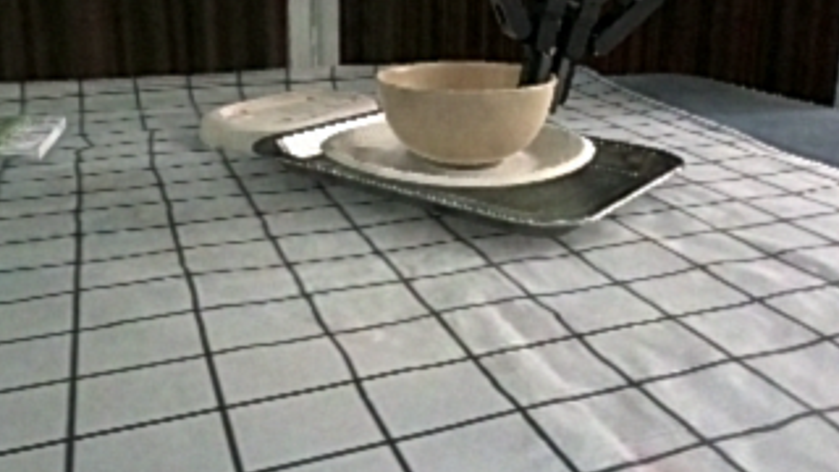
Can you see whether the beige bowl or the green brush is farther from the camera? the green brush
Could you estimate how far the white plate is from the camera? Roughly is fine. 56cm
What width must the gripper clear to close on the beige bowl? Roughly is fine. 10cm
